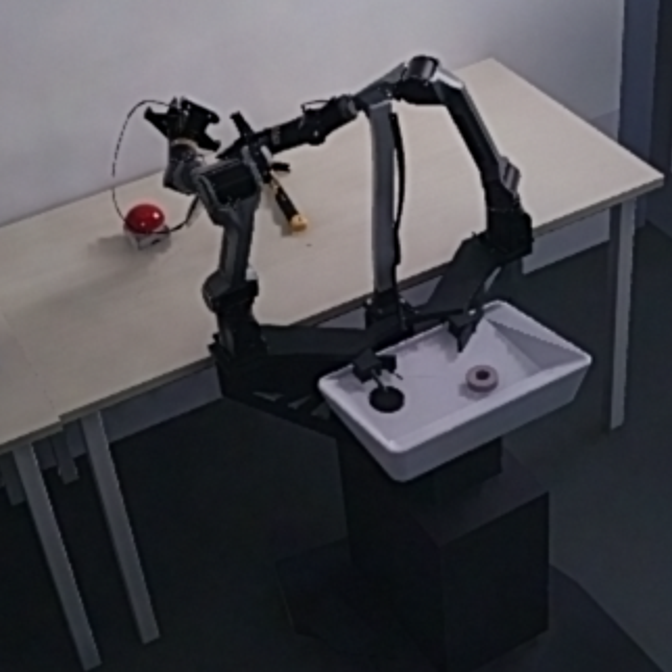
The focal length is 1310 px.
depth of the point at (13, 180): 10 ft
depth of the point at (593, 574): 10 ft
depth of the point at (249, 645): 10 ft
depth of the point at (324, 26): 10 ft
depth of the point at (128, 193): 10 ft
depth of the point at (497, 364): 8 ft
